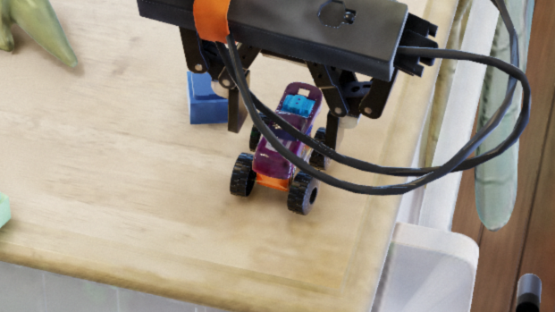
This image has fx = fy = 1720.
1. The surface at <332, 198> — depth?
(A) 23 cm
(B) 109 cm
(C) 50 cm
B
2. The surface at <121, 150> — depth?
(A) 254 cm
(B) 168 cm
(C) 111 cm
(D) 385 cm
C
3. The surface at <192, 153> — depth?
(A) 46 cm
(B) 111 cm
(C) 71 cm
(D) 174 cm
B
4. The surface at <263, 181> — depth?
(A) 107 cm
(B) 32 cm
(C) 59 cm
A
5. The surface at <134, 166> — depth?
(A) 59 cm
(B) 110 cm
B
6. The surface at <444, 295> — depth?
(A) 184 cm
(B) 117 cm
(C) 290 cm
B
